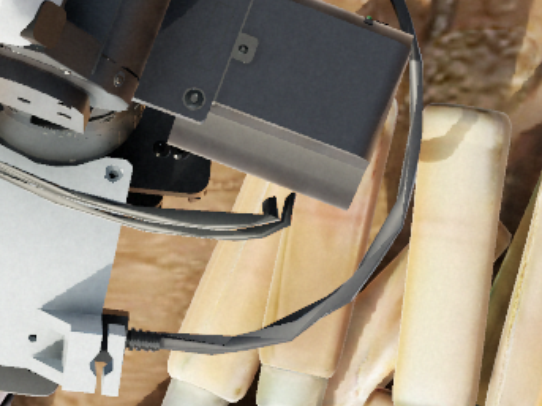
### Is the point at column 79, row 201 set back farther from the camera than the point at column 523, row 70?
nope

### Please compare the point at column 282, row 75 and the point at column 449, row 209 and say which is nearer to the camera.
the point at column 282, row 75

### What's the distance between the point at column 282, row 75 and the point at column 73, row 381?
about 139 mm

### What's the depth to the point at column 405, row 191?
about 1091 mm

### What's the range from the camera to the point at column 73, row 381?
about 1068 mm

